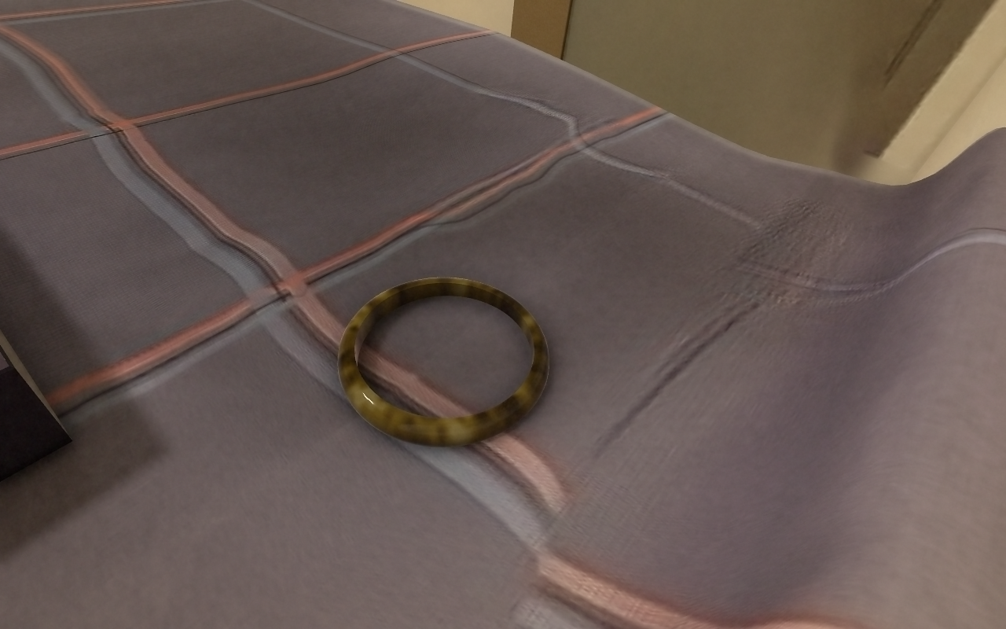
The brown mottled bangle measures 2.4 inches across.
